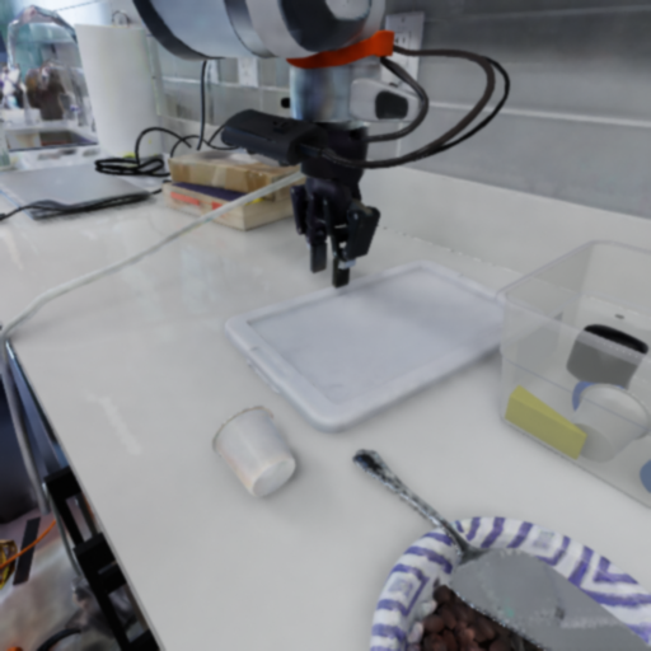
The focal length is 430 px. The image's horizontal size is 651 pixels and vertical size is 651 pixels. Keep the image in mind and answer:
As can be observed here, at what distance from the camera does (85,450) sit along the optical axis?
0.331 metres

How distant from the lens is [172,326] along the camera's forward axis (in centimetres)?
48.9

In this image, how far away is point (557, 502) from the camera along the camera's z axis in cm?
30.0

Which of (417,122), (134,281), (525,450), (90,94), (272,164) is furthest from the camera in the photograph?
(90,94)

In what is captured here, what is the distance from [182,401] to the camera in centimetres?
38.1

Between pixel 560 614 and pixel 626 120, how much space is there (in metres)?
0.538

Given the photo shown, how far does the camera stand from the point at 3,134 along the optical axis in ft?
3.681

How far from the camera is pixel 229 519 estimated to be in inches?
11.17

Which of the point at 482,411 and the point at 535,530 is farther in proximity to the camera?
the point at 482,411

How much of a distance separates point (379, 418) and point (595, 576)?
7.05 inches

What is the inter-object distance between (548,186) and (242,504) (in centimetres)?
55.3

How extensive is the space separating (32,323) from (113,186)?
579mm

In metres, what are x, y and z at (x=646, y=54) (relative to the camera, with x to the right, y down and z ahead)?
(0.346, -0.292, 0.463)

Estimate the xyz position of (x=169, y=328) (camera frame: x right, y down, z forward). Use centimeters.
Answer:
(-17.5, 0.4, 48.4)

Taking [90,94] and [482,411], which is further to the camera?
[90,94]

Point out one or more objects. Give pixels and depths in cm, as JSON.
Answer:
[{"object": "cake server", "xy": [557, 604], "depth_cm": 18.1}, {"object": "tote lid", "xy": [352, 332], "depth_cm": 47.0}, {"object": "paper towel roll", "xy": [131, 78], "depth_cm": 120.0}, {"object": "laptop", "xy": [19, 188], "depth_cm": 92.2}, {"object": "white power cable", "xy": [19, 321], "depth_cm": 45.7}, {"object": "white coffee pod", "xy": [265, 465], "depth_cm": 27.9}]

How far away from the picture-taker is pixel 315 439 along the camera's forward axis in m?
0.346

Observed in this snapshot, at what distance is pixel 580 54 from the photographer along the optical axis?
0.506m
